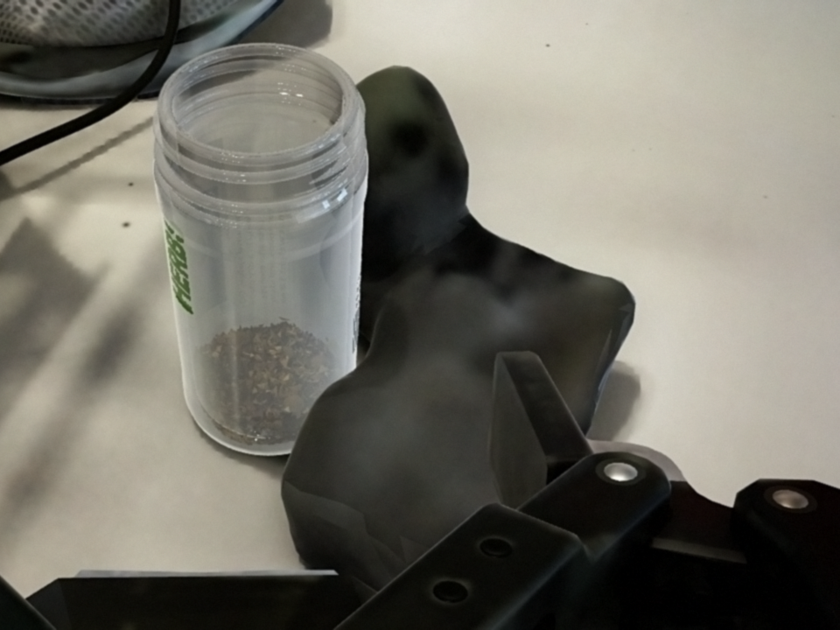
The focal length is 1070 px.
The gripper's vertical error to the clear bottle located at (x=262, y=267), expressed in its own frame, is 0.4 centimeters up.
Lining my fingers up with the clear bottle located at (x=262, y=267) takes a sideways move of 0.4 centimeters right.
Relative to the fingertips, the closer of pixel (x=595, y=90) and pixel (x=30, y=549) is pixel (x=30, y=549).
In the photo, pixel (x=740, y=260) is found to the right of the gripper.
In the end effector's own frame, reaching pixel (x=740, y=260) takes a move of 15.2 centimeters right, 2.8 centimeters down and 14.3 centimeters forward.
